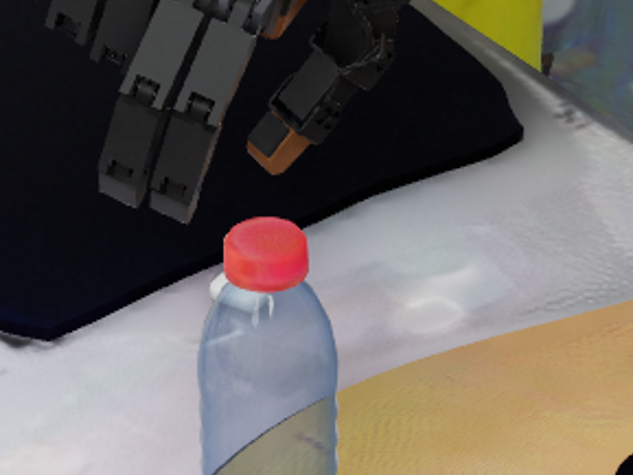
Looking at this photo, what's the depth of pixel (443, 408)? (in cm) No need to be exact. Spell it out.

One hundred sixty-seven centimetres

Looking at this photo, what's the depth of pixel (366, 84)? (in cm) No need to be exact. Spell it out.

One hundred seventy-three centimetres

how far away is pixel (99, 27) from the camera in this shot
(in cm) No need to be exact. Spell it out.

One hundred sixty-six centimetres

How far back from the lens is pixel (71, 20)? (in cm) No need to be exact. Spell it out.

One hundred sixty-seven centimetres

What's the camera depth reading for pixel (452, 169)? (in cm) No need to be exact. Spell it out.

One hundred ninety centimetres

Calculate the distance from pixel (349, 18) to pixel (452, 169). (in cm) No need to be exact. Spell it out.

Twenty-one centimetres

